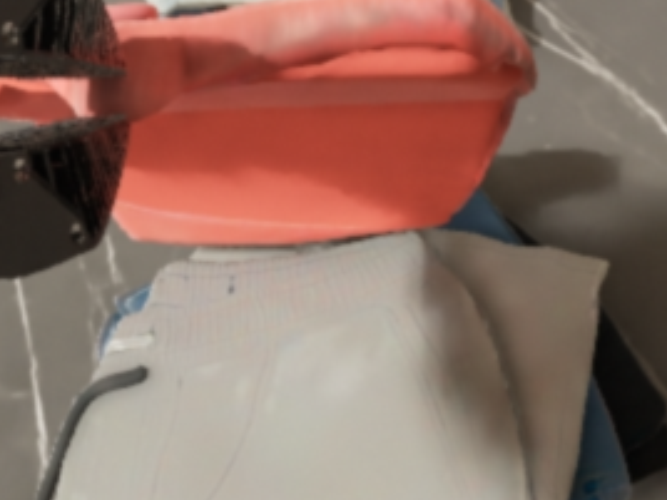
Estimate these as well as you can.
Q1. distance the blue denim shorts at <598, 441> and the grey shorts at <384, 449>
A1. roughly 4.2in

Q2. Find the distance between the point at <521, 264> and the camera.
A2. roughly 16.2in

Q3. Is the blue denim shorts at <598, 441> more distant from the camera than 30in? (Y/N)
A3. N

Q4. Determine the distance from the point at <553, 478> to the point at <83, 488>.
A4. roughly 9.3in

Q5. Out of the point at <90, 359> and the grey shorts at <384, 449>, which one is the farther away?
A5. the point at <90, 359>

